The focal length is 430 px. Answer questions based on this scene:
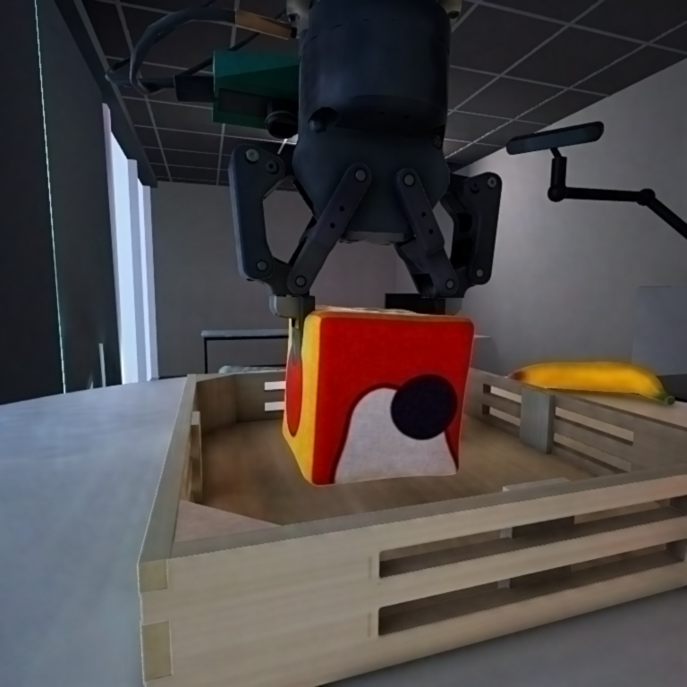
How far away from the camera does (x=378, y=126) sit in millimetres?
206

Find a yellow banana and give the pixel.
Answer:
[555,376]

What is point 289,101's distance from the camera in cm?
27.1

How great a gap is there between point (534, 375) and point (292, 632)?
0.53 metres

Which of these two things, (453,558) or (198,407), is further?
(198,407)

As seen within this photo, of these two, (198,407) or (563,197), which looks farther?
(563,197)

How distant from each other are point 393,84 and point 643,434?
0.25 metres

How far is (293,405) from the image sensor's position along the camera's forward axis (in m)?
0.22

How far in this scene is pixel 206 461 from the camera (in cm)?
31.9

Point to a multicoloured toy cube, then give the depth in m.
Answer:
(361, 371), 0.189 m

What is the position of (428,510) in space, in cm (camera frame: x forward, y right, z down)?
(15.1, 3.0, 5.8)

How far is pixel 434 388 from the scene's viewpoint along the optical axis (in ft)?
0.66

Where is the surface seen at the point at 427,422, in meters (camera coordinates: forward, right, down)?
(0.202, 0.039, 0.037)

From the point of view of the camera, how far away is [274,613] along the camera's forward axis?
0.439 ft

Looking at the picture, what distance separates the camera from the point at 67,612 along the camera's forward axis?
175 millimetres

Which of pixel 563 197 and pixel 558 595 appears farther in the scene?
pixel 563 197

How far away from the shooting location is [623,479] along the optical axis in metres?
0.18

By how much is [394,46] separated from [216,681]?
0.24m
